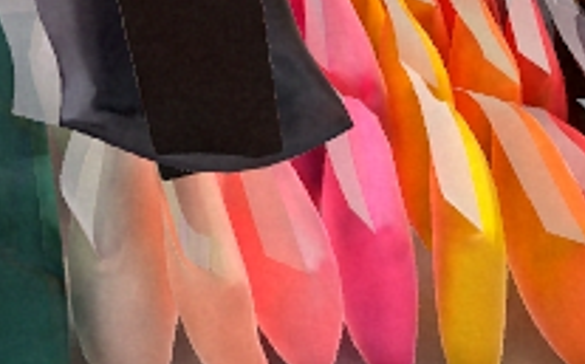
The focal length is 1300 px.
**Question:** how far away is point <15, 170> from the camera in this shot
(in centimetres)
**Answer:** 30.2

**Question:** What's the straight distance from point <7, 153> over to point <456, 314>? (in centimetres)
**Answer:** 11.2

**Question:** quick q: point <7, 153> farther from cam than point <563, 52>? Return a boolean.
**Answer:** False

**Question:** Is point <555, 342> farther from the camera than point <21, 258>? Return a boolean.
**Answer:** True

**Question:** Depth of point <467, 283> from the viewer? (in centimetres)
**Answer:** 30.2

